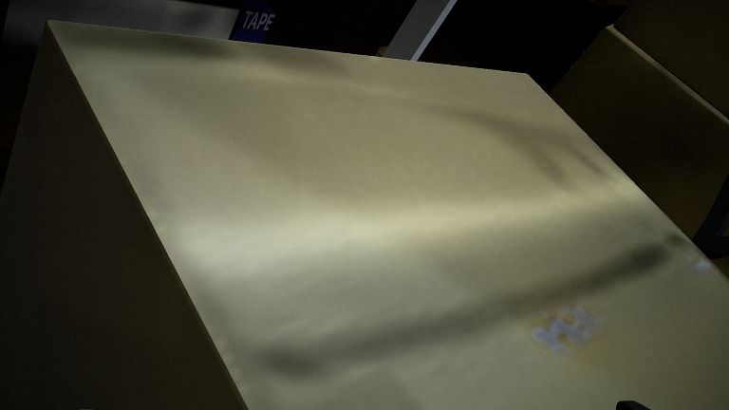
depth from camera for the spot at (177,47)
Roughly 19.8cm from the viewpoint.

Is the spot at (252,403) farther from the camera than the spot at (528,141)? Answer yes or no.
no

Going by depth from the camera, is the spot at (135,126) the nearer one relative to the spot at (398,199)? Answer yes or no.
yes

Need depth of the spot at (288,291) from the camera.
Approximately 15.0cm.

